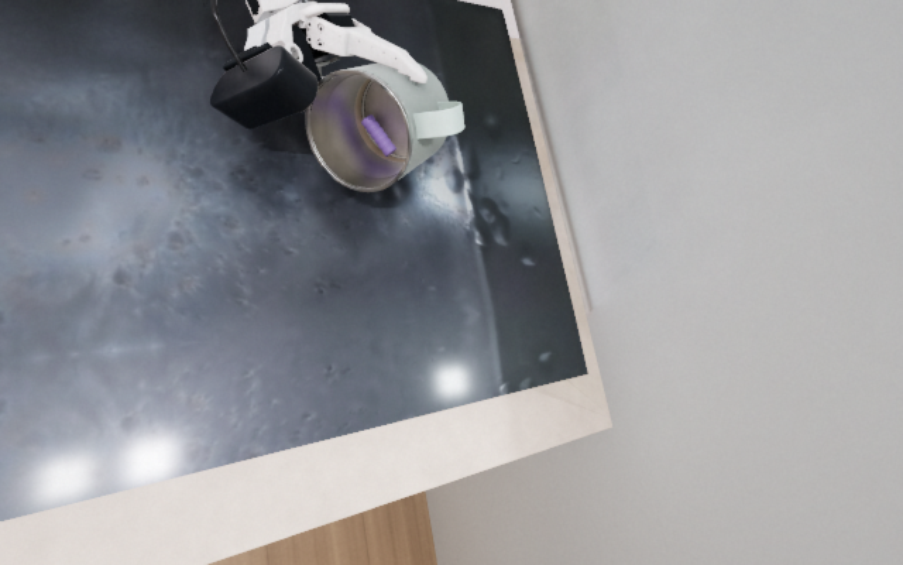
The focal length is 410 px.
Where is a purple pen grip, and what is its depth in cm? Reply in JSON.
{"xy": [387, 147], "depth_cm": 36.9}
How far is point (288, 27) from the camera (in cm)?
28.4
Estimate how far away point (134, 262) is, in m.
0.30
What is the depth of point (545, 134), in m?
0.49
